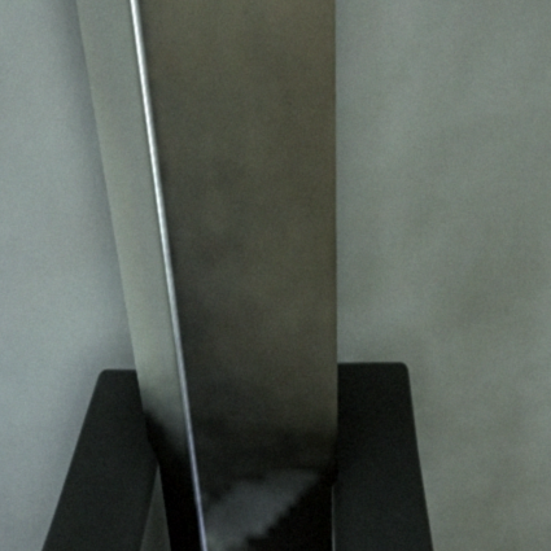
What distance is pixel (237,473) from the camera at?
0.064m
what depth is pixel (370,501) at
0.067m
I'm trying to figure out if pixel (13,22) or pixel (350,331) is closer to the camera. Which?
Pixel (13,22)
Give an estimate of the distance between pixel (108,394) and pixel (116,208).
0.024m
